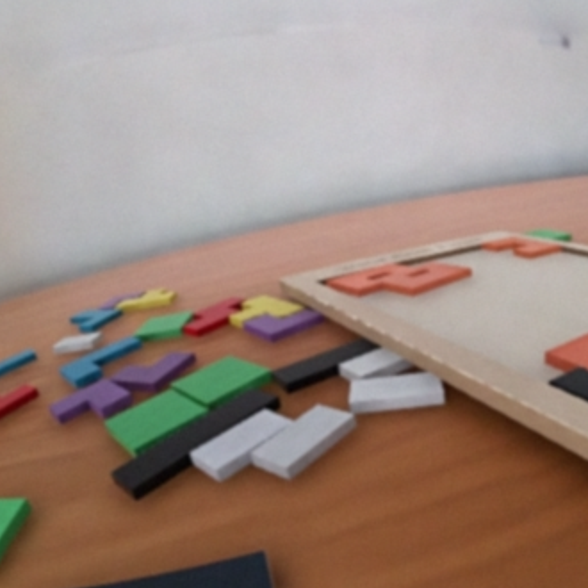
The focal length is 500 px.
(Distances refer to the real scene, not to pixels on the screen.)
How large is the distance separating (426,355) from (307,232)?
0.377 metres

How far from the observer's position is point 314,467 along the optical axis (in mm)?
132

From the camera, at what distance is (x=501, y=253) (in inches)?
11.73

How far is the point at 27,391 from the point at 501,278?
0.804 ft

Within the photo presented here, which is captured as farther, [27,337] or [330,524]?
[27,337]

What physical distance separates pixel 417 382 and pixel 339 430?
33mm

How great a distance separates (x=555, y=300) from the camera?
0.201 m

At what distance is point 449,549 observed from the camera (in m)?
0.092

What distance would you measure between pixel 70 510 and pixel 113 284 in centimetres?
35.6

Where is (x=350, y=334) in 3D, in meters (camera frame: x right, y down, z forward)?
(0.025, 0.018, 0.224)

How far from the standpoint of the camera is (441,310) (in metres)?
0.211

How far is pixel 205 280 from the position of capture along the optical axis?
39.0 cm

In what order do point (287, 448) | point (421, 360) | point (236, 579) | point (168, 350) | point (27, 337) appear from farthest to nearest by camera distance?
point (27, 337) → point (168, 350) → point (421, 360) → point (287, 448) → point (236, 579)

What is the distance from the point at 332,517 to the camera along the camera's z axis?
0.111 m

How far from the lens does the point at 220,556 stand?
104 millimetres

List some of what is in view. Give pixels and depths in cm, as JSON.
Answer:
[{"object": "light wooden puzzle tray", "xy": [485, 360], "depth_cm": 14.7}]

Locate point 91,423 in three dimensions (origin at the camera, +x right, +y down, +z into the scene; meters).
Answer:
(-0.082, 0.049, 0.185)

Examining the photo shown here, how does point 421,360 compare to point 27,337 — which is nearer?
point 421,360
